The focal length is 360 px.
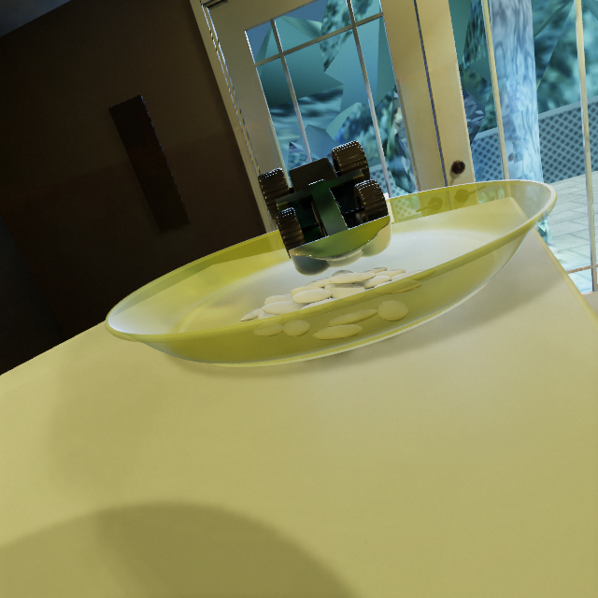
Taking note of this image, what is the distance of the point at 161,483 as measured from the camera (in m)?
0.074

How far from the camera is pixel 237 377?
0.109 m

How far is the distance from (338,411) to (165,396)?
5.9 centimetres

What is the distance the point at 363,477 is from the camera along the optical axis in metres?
0.061

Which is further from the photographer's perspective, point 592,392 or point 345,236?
point 345,236

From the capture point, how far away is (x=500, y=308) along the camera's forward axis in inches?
3.98

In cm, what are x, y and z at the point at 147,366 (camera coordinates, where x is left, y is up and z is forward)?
(5.8, -2.6, 14.0)

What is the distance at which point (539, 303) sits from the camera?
0.320 ft

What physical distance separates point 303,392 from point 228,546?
1.55 inches

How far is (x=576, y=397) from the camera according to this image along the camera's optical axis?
0.207 feet

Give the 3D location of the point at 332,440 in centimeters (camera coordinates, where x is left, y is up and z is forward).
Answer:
(-0.6, -2.8, 7.1)

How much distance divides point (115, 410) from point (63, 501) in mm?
36

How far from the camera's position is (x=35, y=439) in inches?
4.31

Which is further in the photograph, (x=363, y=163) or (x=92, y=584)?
(x=363, y=163)

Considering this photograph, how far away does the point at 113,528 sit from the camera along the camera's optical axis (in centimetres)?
6.6

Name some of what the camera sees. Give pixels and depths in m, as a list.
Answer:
- pumpkin seed (342, 278): 0.139 m
- toy (326, 206): 0.179 m

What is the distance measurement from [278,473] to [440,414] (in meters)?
0.032

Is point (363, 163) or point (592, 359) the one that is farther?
point (363, 163)
